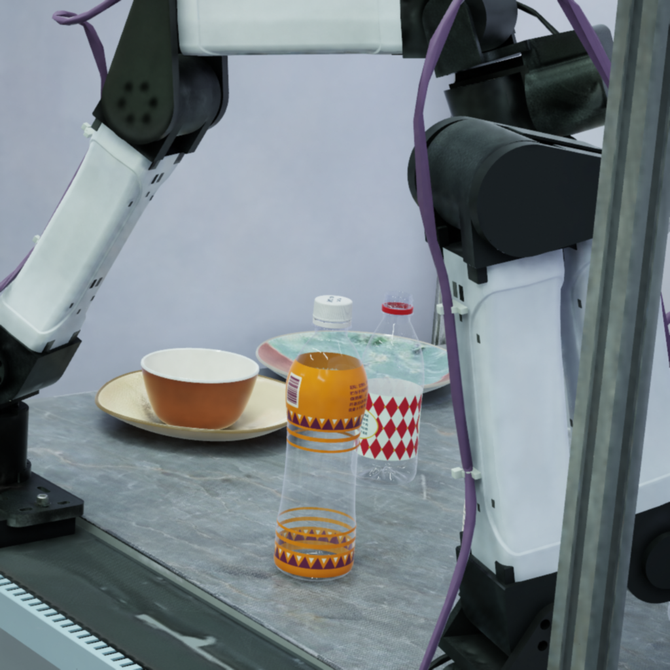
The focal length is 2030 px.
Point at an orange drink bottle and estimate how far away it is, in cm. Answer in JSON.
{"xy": [313, 409], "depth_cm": 154.8}
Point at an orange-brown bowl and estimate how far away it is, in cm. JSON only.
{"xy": [220, 375], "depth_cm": 198.7}
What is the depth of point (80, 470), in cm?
180.2
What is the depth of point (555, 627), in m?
0.786
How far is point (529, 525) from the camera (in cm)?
117.5
